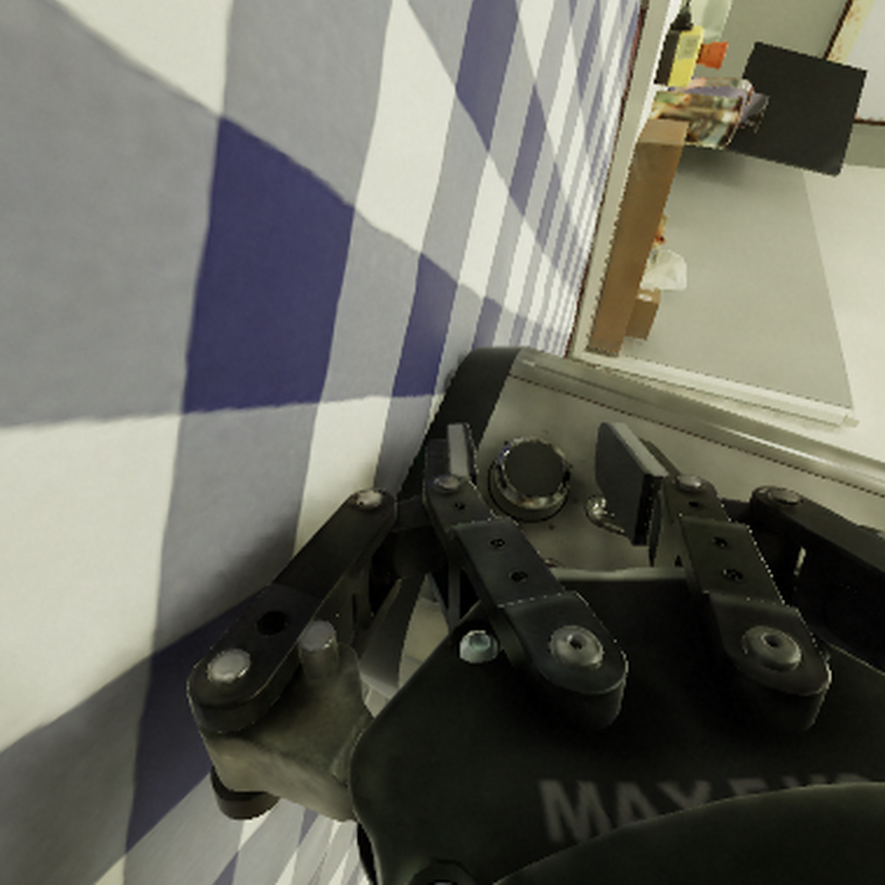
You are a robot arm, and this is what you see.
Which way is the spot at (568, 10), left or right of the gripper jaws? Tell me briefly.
Going by the photo, right.

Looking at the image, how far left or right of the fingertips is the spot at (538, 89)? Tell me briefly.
About 1.1 cm to the right.

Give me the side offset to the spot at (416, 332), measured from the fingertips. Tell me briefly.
That's 3.8 cm to the left.

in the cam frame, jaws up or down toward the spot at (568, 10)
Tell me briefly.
Up from the camera's view.

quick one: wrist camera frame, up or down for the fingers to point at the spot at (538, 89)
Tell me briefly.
Head up to aim at the spot at (538, 89).

